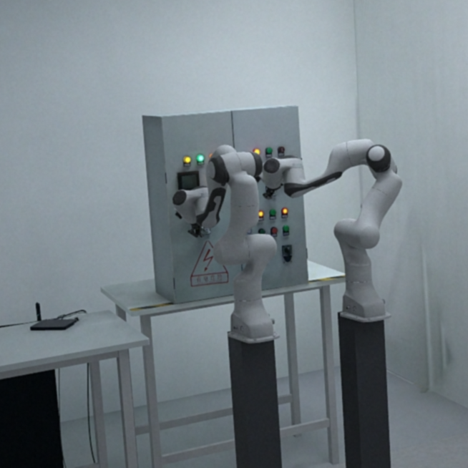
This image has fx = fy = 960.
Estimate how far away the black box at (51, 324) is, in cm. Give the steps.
True size ≈ 17.6 cm
Endpoints: (32, 324), (72, 324)
Apparent size = 72 - 32 = 40 px
Depth = focal length * true size / apparent size = 960 * 17.6 / 40 = 422.4 cm
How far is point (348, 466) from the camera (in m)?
4.08
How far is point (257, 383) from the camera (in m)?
3.74
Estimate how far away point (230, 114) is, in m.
4.33
